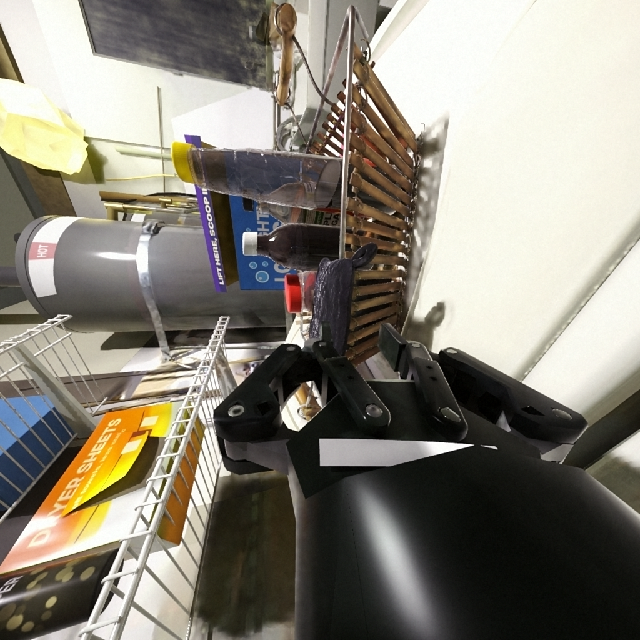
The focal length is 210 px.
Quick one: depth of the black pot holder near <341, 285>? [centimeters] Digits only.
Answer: 17.5
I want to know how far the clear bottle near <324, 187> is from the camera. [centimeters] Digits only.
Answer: 21.9
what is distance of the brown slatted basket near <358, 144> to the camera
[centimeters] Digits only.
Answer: 17.7
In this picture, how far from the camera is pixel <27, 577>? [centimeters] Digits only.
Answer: 17.4
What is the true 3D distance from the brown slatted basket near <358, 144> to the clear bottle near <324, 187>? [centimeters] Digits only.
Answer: 5.2
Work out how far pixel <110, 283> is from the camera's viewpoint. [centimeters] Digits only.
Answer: 72.9
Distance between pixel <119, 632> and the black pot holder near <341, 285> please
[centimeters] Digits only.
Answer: 31.8
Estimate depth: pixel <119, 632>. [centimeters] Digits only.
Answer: 15.6
